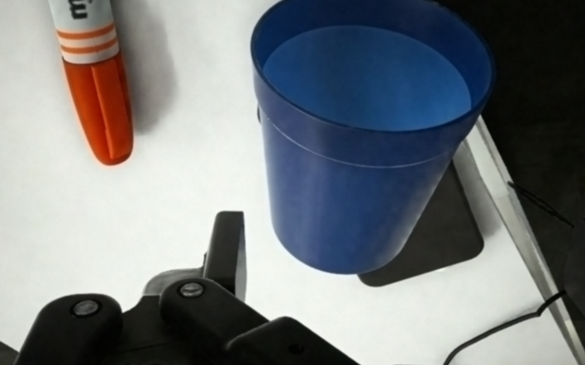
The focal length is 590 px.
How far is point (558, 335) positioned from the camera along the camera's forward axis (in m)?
0.38

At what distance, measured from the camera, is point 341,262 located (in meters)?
0.22

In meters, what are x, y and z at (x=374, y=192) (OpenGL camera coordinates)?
(0.025, -0.003, -0.182)

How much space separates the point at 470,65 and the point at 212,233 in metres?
0.11

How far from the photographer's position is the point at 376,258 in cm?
22.0

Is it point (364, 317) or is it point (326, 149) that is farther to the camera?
point (364, 317)

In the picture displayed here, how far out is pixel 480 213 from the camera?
0.986 feet

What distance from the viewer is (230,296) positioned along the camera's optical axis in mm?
109

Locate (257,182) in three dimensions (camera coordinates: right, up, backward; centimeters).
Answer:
(-1.7, 0.0, -28.3)

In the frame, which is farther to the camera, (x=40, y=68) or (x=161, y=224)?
(x=161, y=224)

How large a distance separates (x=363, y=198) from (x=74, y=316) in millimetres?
102

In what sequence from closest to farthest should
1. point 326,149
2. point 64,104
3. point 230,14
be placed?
1. point 326,149
2. point 230,14
3. point 64,104

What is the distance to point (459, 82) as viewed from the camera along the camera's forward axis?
20.2 centimetres

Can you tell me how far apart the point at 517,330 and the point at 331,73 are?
231mm

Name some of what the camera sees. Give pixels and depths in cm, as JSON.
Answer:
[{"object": "marker", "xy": [85, 29], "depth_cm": 21.0}, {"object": "blue cup", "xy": [337, 132], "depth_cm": 16.1}, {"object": "black usb cable", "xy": [518, 320], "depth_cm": 35.5}]

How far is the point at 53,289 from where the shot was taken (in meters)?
0.33

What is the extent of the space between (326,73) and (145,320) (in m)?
0.14

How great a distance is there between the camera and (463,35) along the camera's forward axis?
0.651ft
